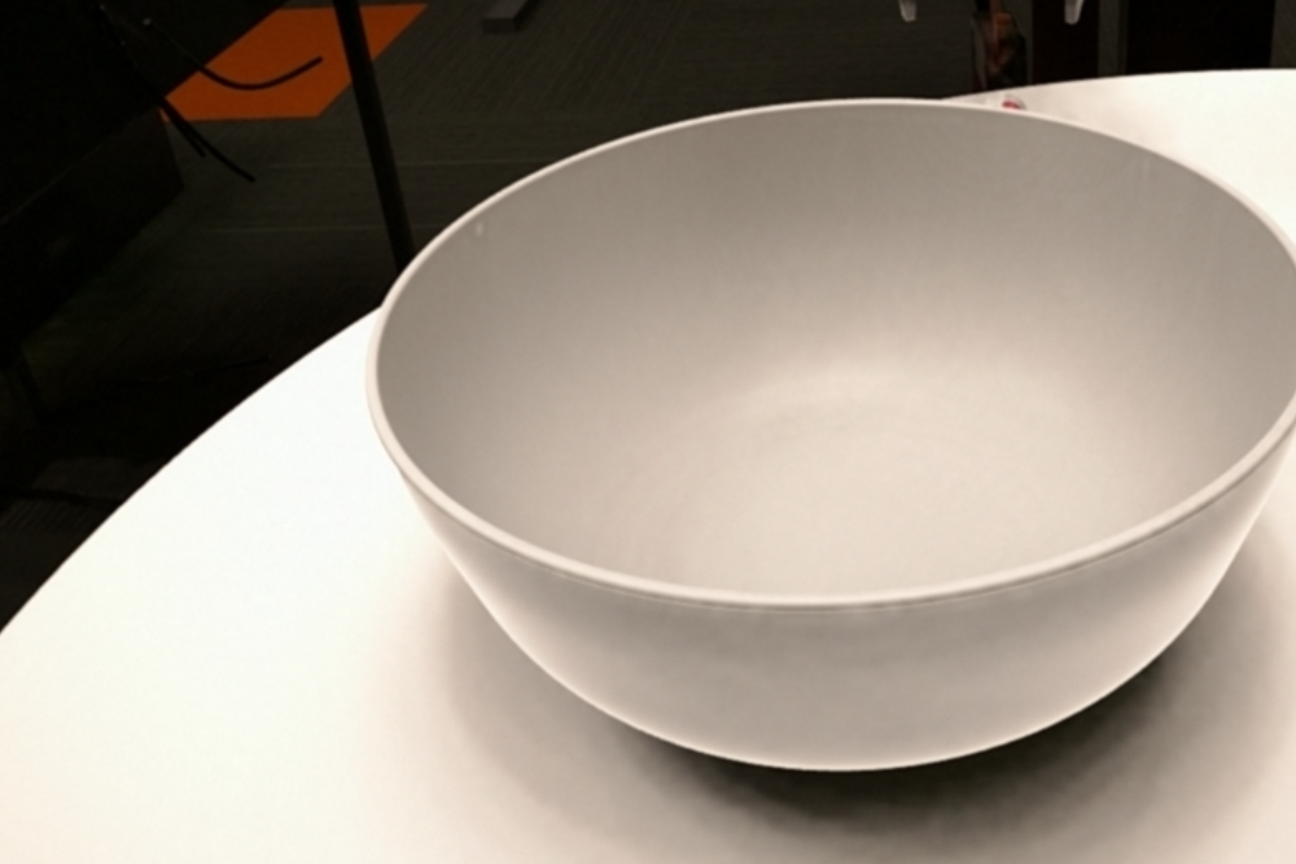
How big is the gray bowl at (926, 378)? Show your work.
Real span ≈ 15.5 cm
Edges: (377, 434), (1295, 434)
Span in the image = 1295 − 377 = 918 px
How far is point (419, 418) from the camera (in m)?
0.261
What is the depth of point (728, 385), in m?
0.331
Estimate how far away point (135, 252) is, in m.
2.081
